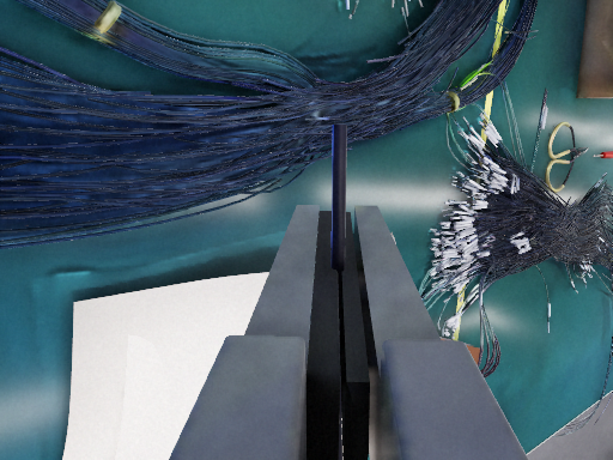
* **the yellow handled scissors at [576, 153]–pixel [323, 121] distance:** 0.453 m
* **distance camera to the yellow handled scissors at [576, 153]:** 0.582 m
* **estimated depth of pixel [46, 332]:** 0.224 m
* **range to pixel [372, 6]:** 0.324 m
* **lens-to-pixel [238, 298] distance:** 0.256 m
* **distant one of pixel [95, 433], pixel [513, 412]:** pixel [513, 412]
